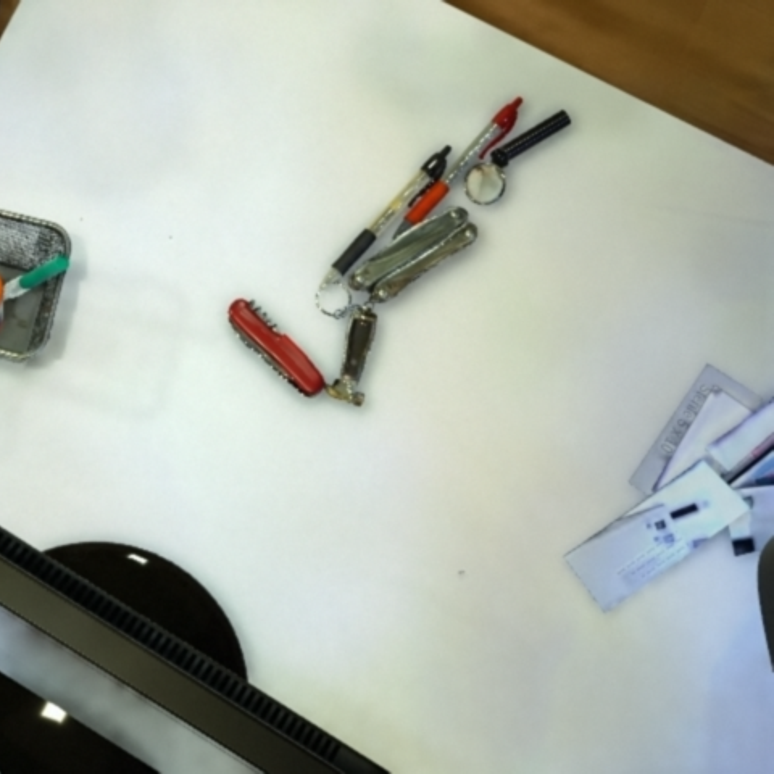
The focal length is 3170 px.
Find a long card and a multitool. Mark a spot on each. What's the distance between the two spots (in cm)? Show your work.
Long card: at (634, 532), depth ~ 227.5 cm
Multitool: at (387, 265), depth ~ 228.7 cm
Gap in the image plane ~ 26.1 cm
Depth gap = 228.7 - 227.5 = 1.2 cm
Distance = sqrt(gap in the image plane**2 + depth gap**2) = sqrt(26.1**2 + 1.2**2) = 26.1 cm
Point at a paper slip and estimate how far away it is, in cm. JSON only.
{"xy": [726, 415], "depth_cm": 229.3}
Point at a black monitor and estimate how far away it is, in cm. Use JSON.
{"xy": [147, 636], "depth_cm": 188.4}
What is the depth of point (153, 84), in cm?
232.3
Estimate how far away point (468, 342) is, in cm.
229.8
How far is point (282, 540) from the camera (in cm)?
226.5
